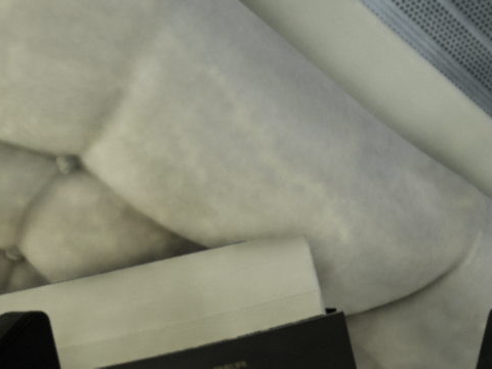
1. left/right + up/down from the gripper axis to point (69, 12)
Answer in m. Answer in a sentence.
To line the gripper up with point (69, 12) in its own frame, it should move 0.051m left and 0.063m up.
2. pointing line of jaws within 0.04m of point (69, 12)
No
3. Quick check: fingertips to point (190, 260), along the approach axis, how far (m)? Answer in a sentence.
In the gripper's forward direction, the gap from the tips to point (190, 260) measures 0.049m.
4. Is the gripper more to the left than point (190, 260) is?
No
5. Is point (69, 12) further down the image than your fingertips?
No.
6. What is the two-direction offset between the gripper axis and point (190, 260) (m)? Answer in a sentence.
To center point (190, 260) on the tool axis, the gripper moves 0.029m left and 0.015m down.
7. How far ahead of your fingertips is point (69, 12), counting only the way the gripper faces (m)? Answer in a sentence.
The forward offset of point (69, 12) from the gripper's fingertips along the tool axis is 0.035m.
